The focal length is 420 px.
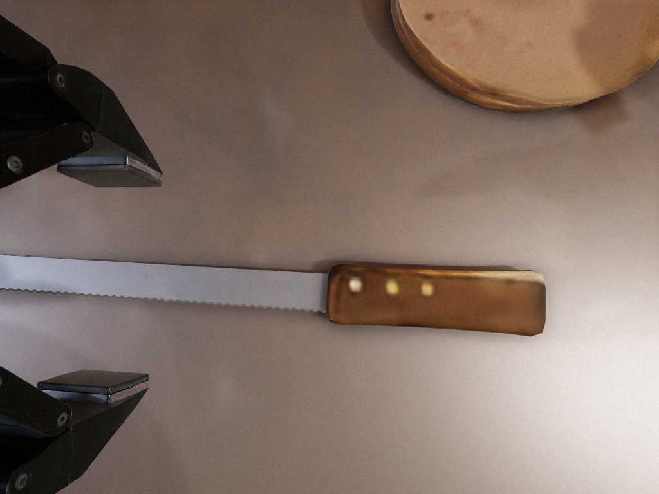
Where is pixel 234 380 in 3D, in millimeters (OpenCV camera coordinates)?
(-57, 80, 252)

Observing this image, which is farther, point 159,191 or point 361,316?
point 159,191

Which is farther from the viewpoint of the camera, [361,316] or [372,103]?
[372,103]

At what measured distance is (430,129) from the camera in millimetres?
264

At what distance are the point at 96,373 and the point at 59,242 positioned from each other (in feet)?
0.488

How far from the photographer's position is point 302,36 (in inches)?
10.69

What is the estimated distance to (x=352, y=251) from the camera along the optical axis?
25.8 cm

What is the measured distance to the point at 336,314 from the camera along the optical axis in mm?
239

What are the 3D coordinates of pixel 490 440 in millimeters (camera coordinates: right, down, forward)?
(93, 112, 246)

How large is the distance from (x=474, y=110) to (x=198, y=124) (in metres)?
0.174

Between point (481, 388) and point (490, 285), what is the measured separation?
6.2 cm

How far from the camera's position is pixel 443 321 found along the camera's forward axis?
237mm

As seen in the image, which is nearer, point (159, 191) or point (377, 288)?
point (377, 288)

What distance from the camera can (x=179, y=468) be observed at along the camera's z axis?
9.78 inches

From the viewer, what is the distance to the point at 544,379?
9.77 inches

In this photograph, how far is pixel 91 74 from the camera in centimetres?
11.5

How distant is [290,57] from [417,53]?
0.080 metres
